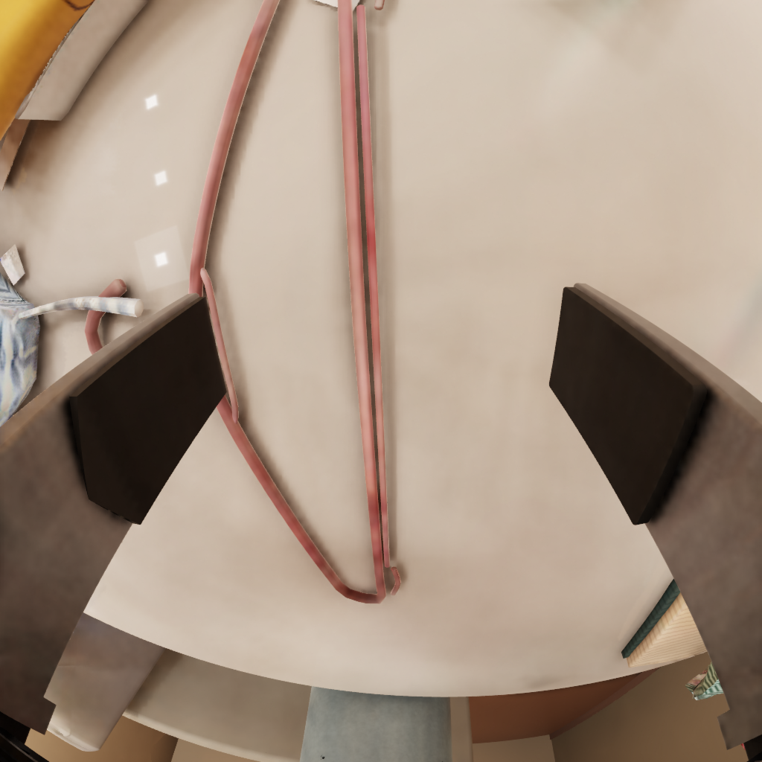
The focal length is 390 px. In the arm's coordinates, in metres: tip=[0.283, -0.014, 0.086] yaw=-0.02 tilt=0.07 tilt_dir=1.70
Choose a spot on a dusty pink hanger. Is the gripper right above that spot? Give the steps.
Dusty pink hanger: pixel (201, 237)
Where the gripper would land: (389, 301)
Gap right in the image ≈ -0.064 m
Gap up in the image ≈ 0.029 m
Image right, in the arm's axes = (cos(yaw), sin(yaw)) = (cos(-0.02), sin(-0.02)) = (1.000, -0.020)
Image up, in the arm's axes = (-sin(yaw), cos(yaw)) = (0.020, 1.000)
Move = gap right × image right + gap up × image up = -0.064 × (1.000, -0.020) + 0.029 × (0.020, 1.000) = (-0.063, 0.030) m
New position = tip + move = (0.283, -0.014) + (-0.063, 0.030) = (0.220, 0.016) m
Distance to move = √((-0.063)² + 0.030²) = 0.070 m
Lined up (within 0.02 m)? 0.070 ≥ 0.02, so no
